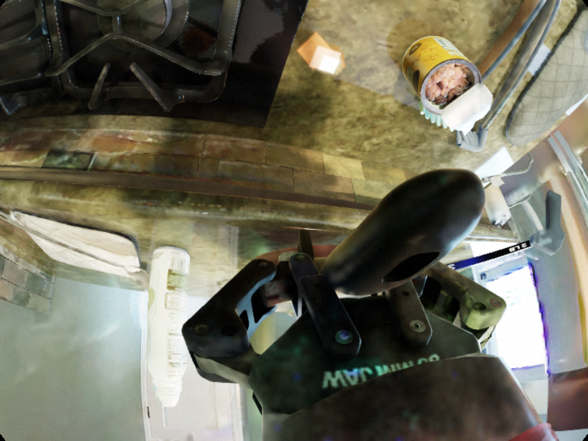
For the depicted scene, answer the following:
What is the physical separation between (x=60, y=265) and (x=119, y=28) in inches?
20.04

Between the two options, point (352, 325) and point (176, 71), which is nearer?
point (352, 325)

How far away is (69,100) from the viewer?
23.1 cm

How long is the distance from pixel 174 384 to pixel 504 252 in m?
0.68

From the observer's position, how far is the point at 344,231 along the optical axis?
0.29m

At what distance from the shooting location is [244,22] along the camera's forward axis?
0.20 m

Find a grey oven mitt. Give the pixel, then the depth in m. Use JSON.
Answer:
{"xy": [547, 98], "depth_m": 0.220}

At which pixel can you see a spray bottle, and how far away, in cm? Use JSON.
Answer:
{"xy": [164, 336], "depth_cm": 24.0}

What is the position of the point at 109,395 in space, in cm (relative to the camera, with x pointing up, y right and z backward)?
(-82.3, -87.0, -74.0)

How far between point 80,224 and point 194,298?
1.63 m

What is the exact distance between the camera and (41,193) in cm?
17.9

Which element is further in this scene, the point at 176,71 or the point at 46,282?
the point at 46,282

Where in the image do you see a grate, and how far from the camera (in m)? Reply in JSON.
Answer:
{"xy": [102, 90], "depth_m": 0.209}

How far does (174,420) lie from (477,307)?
1.98 m

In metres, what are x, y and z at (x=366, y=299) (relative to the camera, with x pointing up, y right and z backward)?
(-0.032, 0.030, -0.096)

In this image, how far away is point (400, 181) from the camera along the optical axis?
1.438ft

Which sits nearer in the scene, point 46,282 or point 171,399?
point 171,399

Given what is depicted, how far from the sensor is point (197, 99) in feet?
0.85

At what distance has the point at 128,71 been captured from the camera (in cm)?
22.6

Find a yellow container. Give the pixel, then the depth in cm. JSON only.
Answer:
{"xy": [426, 52], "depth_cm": 20.7}

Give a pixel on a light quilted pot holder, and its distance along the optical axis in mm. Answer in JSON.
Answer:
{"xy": [125, 249], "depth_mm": 273}

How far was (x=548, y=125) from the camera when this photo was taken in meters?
0.27
